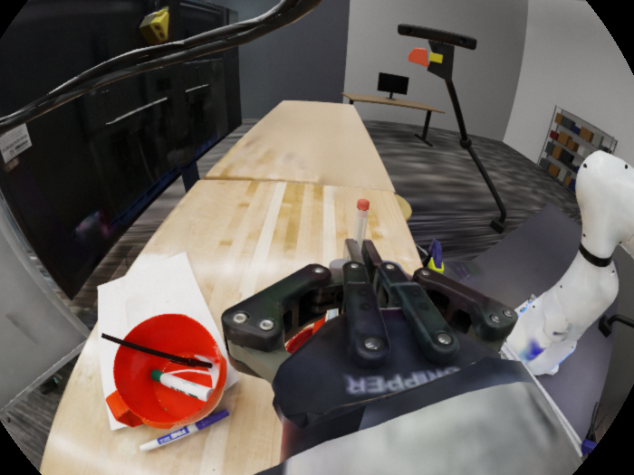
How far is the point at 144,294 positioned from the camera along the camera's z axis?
1.182 feet

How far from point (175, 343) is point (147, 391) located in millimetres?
82

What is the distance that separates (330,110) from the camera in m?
1.57

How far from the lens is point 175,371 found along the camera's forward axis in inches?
10.62

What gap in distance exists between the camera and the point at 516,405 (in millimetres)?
26

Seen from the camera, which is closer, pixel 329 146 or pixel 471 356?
pixel 471 356

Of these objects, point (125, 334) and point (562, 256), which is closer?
point (125, 334)

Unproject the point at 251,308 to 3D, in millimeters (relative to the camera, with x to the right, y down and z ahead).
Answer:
(-24, 26, 86)

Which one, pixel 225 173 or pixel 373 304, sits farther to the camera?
pixel 225 173

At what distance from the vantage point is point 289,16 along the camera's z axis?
0.194 ft

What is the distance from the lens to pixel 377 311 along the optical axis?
3.27 inches

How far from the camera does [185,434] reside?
0.20 metres

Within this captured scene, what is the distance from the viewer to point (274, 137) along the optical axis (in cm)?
101.8

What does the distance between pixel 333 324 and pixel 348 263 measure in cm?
4.3

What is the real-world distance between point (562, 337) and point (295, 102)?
206.0 cm

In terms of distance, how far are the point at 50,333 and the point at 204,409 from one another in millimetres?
1284

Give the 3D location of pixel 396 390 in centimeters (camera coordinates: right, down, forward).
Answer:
(2.3, 4.3, 5.9)
